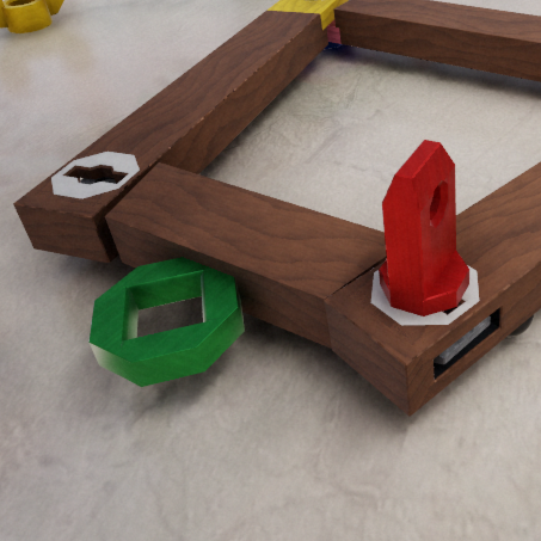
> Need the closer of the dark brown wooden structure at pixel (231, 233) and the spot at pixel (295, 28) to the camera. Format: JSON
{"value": "dark brown wooden structure at pixel (231, 233)"}
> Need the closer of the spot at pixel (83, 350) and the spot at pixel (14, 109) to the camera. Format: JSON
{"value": "spot at pixel (83, 350)"}
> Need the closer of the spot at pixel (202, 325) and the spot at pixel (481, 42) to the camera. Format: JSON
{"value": "spot at pixel (202, 325)"}
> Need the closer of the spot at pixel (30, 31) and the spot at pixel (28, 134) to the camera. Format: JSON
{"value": "spot at pixel (28, 134)"}
